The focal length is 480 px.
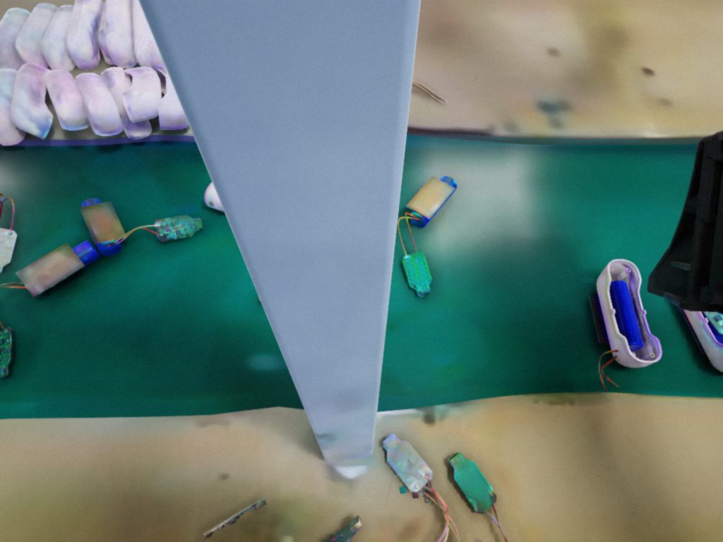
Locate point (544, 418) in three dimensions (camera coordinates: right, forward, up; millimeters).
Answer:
(140, 365, -113)

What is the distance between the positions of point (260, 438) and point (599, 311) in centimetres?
30.2

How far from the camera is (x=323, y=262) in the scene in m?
0.11

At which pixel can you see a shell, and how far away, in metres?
(625, 274), 0.415 metres

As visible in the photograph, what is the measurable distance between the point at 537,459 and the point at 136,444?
29.5 centimetres

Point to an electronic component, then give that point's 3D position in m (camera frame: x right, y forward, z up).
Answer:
[473,484], at (0.079, 0.335, -0.150)

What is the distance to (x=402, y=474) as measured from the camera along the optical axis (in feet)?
1.11

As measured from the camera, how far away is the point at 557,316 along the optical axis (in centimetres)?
41.9

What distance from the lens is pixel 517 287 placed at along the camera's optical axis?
43.3cm

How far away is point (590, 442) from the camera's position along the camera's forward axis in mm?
356

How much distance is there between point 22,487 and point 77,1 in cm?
50.8

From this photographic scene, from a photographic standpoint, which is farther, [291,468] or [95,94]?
[95,94]

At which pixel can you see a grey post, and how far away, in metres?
[258,95], 0.069 metres

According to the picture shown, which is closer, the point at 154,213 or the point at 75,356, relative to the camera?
the point at 75,356

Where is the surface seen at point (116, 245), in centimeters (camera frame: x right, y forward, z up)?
(-22.2, 43.1, 2.3)

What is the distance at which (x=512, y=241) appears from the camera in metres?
0.46

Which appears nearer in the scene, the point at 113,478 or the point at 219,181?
the point at 219,181

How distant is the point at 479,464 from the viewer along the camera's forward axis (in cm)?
34.8

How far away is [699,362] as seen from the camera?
0.40 m

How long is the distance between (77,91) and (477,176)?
16.15 inches
